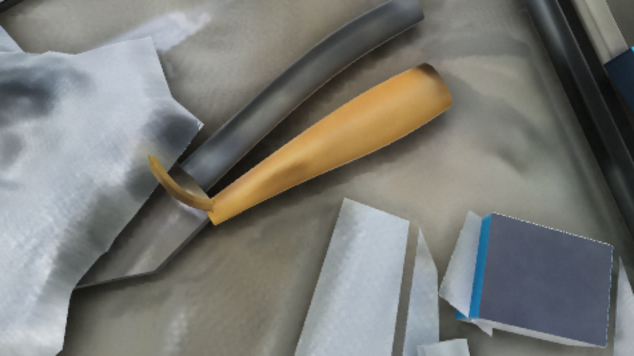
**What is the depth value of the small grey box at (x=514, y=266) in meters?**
0.247

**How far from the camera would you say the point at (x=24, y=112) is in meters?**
0.262

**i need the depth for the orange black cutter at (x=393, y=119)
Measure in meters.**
0.272

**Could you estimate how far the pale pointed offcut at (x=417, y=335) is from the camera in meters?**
0.270

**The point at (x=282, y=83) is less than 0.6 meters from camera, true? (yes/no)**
yes

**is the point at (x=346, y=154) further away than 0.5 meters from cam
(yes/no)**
no

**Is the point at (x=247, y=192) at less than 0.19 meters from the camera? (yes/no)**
no

